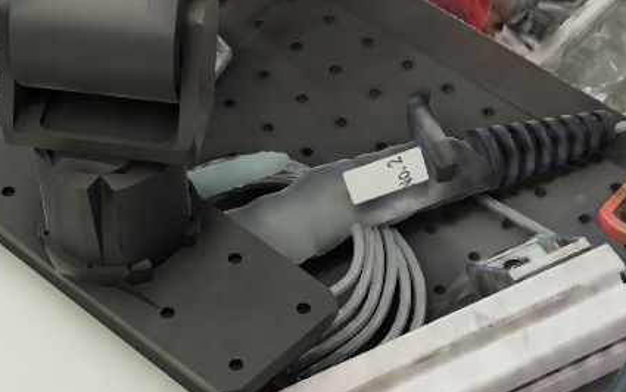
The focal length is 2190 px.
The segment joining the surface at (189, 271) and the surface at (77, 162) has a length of 7.5 cm.
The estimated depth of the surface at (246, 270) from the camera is 92.6 cm.
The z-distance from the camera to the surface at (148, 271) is 91.8 cm.
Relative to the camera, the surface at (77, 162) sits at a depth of 88.4 cm.
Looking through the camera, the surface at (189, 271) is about 92.6 cm away.
